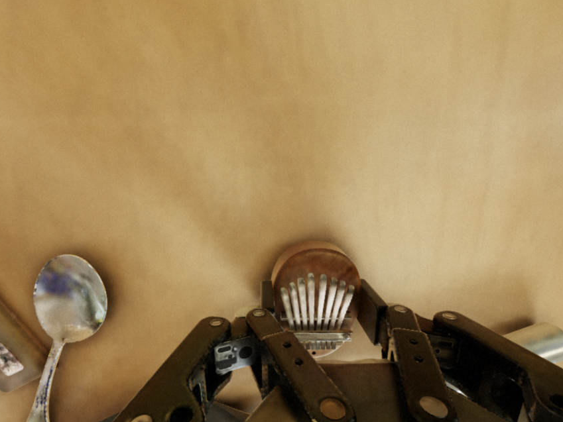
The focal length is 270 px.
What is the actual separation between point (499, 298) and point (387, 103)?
0.144m

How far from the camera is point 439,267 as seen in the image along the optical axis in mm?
169

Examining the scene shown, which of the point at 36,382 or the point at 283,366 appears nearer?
the point at 283,366

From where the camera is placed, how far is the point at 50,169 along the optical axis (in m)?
0.145

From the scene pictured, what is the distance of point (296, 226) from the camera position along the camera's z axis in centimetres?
15.9

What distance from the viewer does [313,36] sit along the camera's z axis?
5.72 inches

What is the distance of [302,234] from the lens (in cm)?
16.0

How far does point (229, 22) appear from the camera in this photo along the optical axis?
142 millimetres

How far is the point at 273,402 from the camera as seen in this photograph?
7.1 centimetres

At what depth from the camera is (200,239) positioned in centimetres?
15.6

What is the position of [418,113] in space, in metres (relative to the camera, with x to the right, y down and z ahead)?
(0.072, -0.049, 0.154)

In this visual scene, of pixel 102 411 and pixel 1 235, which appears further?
pixel 102 411

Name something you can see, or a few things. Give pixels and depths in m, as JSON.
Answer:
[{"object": "silver spoon", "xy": [64, 282], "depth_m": 0.149}]

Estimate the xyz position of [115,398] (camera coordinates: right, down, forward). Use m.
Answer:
(-0.115, 0.131, 0.169)

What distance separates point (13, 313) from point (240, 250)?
0.145 meters

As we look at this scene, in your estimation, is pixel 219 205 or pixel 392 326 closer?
pixel 392 326

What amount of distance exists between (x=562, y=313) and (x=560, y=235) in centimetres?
5.6

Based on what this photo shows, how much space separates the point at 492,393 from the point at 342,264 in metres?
0.077
